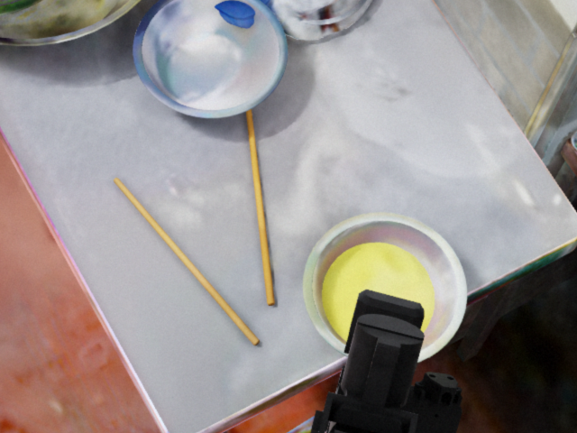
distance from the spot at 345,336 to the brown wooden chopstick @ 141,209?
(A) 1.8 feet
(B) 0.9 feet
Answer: (B)
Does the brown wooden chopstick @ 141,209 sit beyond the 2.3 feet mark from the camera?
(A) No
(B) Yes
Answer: (B)
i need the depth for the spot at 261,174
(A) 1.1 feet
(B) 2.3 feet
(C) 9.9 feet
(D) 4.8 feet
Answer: (D)
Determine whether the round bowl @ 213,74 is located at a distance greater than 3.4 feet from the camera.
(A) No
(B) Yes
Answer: (B)
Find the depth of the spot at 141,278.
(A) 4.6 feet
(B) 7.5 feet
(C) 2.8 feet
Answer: (A)
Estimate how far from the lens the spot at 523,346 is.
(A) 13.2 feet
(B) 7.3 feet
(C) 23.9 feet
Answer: (B)
